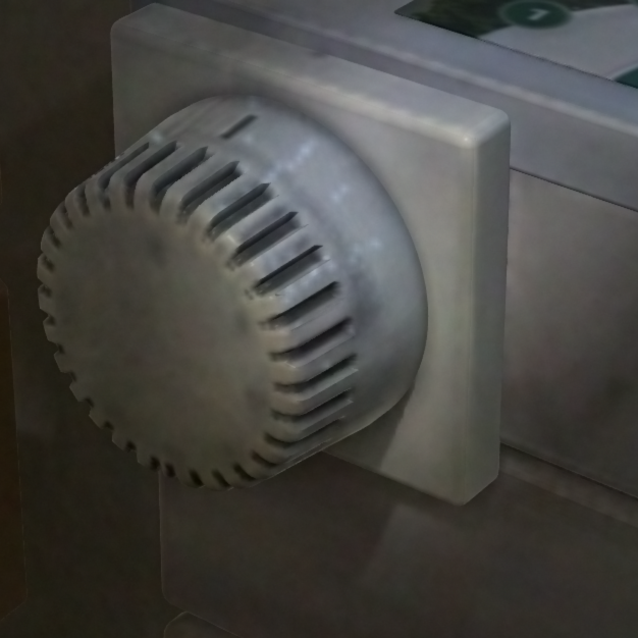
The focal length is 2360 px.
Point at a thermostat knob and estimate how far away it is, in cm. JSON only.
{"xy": [294, 306], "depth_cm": 38.1}
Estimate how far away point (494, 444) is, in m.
0.424
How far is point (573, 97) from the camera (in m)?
0.386
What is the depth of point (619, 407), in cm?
40.5
